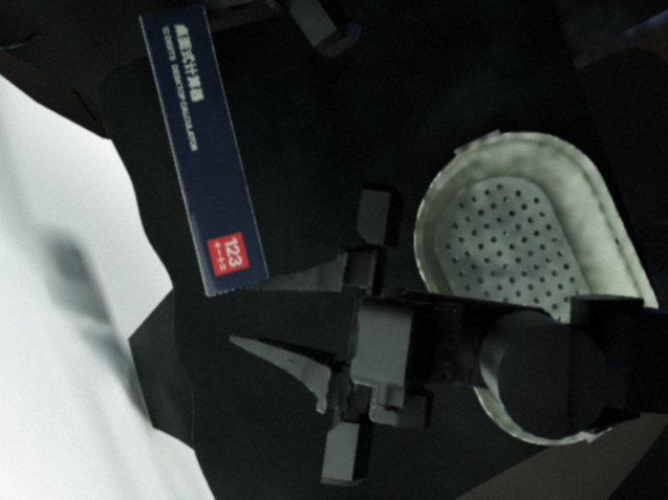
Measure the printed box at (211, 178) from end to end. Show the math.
True size ≈ 17.7 cm
Edges: (171, 9), (238, 288)
Size in pixels = √((238 - 171)² + (288 - 9)²) = 287 px
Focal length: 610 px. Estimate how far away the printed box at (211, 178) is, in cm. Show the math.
Distance = focal length × true size / size in pixels = 610 × 17.7 / 287 = 37.6 cm
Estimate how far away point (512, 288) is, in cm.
64.1
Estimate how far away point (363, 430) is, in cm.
37.4
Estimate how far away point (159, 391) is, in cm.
60.1
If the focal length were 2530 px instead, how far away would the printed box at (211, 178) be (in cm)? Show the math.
Distance = focal length × true size / size in pixels = 2530 × 17.7 / 287 = 156.0 cm
